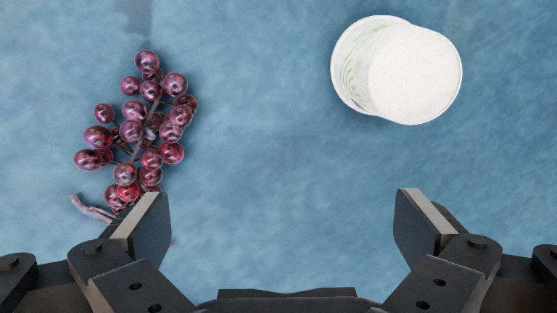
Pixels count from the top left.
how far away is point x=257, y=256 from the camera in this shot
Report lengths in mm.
Looks like 355 mm.

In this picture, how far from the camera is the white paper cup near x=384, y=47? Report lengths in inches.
Maybe 8.6 in.

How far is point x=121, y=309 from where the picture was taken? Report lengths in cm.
Looks like 7.3 cm.

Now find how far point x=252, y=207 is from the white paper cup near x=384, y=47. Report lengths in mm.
My estimate is 181 mm.

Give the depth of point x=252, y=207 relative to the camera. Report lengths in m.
Estimated at 0.341 m.

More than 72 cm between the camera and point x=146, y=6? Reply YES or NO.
NO

